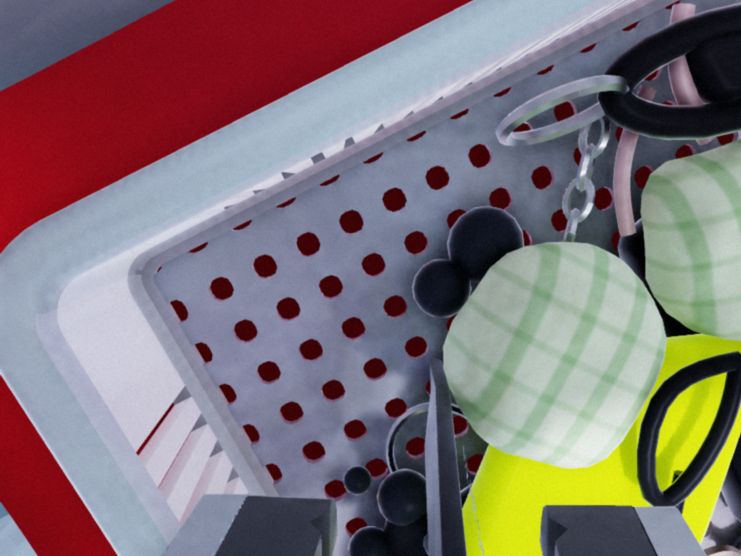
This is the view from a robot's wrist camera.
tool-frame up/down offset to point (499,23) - 62 millimetres up
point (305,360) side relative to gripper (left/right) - left
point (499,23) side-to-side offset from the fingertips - 7 millimetres right
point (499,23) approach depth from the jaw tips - 23 millimetres
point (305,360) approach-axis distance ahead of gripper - 60 millimetres
